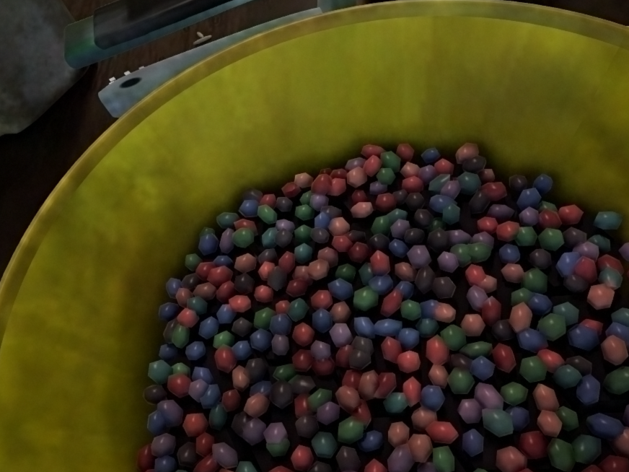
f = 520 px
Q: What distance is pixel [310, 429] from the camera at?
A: Somewhere near 0.121 meters.
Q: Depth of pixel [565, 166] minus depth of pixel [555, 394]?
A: 0.026 meters more distance.
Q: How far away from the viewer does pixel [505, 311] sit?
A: Somewhere near 0.133 meters.
